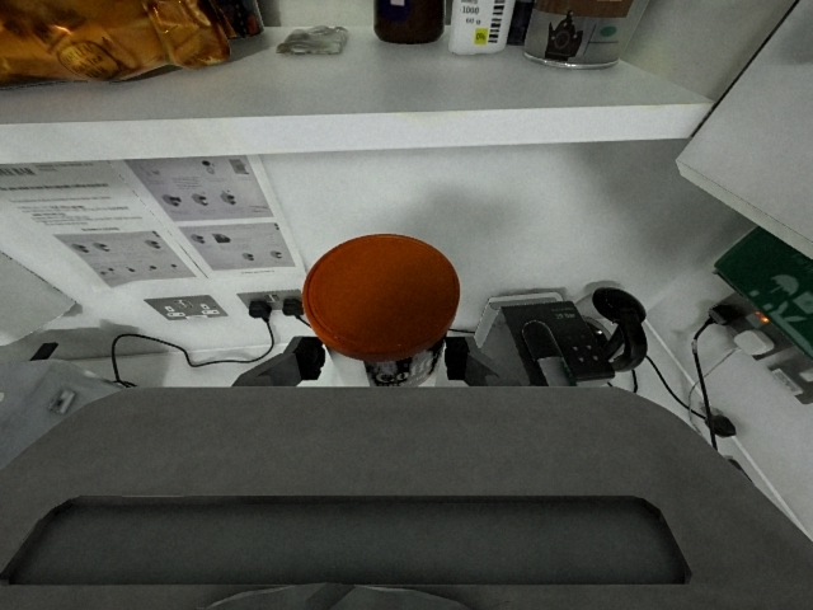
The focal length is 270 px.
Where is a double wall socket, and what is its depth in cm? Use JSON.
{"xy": [200, 303], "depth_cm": 63.5}
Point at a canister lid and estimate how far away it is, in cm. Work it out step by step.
Location: (412, 282)
Opposite edges: (302, 298), (459, 298)
Size in the image = 459 − 302 = 157 px
Physical size ≈ 7.3 cm
Distance from the camera = focal length × physical size ÷ size in the image = 270 × 7.3 ÷ 157 = 12.6 cm
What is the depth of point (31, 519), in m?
0.061
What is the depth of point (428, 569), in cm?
5.6
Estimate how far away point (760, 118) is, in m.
0.136
